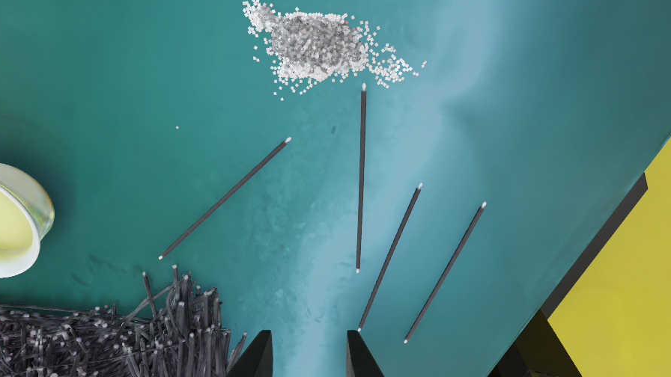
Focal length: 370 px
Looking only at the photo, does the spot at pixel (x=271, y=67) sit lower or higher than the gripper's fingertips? higher
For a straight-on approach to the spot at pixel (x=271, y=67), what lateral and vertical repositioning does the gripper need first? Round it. left 2cm / up 7cm
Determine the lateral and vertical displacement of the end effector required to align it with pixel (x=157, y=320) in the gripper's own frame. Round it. left 9cm / down 7cm
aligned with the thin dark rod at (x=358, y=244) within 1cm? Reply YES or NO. NO
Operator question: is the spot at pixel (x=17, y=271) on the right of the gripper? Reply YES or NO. NO
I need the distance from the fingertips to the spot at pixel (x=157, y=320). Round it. approx. 14cm
